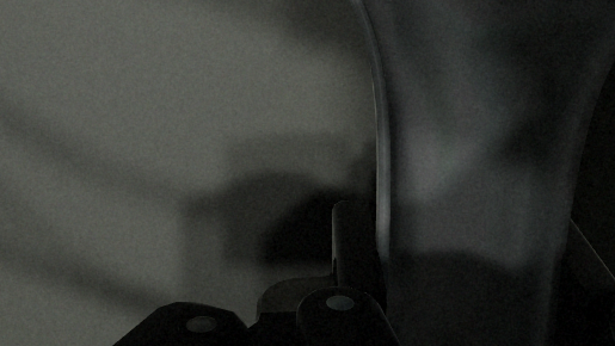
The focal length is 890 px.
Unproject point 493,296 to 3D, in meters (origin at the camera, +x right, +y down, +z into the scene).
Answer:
(0.032, 0.021, 0.154)

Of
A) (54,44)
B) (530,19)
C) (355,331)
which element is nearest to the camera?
(355,331)

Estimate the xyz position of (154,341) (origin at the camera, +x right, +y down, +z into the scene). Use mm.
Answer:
(-19, 21, 112)

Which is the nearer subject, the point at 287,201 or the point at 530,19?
the point at 530,19

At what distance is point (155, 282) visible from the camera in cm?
20.6

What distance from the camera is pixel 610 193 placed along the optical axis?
20.4cm

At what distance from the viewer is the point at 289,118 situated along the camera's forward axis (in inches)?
7.76

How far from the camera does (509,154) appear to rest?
0.489 ft

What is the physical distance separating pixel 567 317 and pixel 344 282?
3.7 centimetres

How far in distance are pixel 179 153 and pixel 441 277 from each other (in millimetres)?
72

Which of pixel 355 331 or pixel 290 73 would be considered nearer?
pixel 355 331

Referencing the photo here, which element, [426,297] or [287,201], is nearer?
[426,297]

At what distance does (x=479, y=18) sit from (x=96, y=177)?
9.6 centimetres

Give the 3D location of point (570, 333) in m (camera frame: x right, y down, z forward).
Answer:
(0.041, 0.025, 0.138)

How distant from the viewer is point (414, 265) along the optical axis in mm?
152

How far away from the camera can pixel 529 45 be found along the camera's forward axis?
0.145 m

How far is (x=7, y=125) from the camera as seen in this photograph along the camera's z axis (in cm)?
19.5

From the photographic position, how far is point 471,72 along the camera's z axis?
146 millimetres

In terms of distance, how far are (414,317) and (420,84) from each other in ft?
0.132

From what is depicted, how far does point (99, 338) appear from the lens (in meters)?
0.208

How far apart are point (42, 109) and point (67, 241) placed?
3.0 cm

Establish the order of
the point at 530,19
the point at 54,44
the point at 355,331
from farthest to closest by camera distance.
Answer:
the point at 54,44 → the point at 530,19 → the point at 355,331

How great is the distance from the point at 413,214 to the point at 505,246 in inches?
0.67
